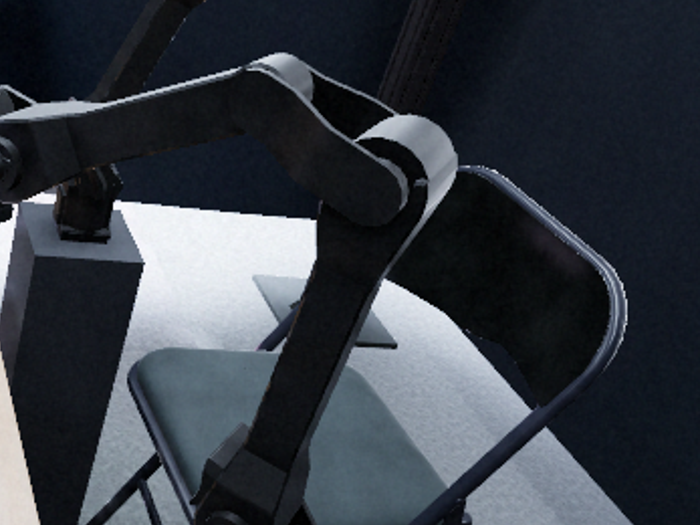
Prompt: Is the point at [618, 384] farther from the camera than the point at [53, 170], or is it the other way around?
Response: point at [618, 384]

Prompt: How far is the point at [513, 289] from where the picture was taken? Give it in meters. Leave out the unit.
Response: 1.24

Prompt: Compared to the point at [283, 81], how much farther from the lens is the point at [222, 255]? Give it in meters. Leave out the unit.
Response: 2.08

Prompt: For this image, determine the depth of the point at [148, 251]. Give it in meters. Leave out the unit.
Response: 2.49

